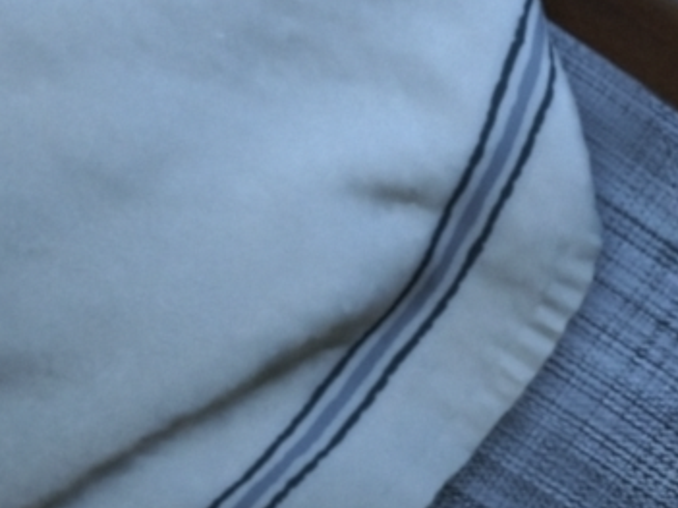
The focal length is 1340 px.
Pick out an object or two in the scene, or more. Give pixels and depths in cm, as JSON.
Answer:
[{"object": "white kitchen towel", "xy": [362, 55], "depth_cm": 38.9}]

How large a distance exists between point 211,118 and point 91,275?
6.1 centimetres

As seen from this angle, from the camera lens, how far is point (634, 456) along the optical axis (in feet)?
1.377

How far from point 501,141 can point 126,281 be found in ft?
0.394

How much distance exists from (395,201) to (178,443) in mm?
106

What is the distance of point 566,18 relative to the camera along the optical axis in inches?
15.14

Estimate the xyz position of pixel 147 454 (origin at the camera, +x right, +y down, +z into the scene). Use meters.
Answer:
(-0.060, 0.064, 0.437)

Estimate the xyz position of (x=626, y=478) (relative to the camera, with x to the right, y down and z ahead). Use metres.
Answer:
(0.092, 0.072, 0.422)

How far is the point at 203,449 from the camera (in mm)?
433

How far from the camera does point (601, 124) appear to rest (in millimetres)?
389

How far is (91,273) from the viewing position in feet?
1.371

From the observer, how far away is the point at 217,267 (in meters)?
0.412

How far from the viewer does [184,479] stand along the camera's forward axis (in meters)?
0.435

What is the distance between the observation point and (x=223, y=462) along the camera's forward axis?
43.2 cm

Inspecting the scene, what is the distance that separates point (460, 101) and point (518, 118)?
0.057 ft
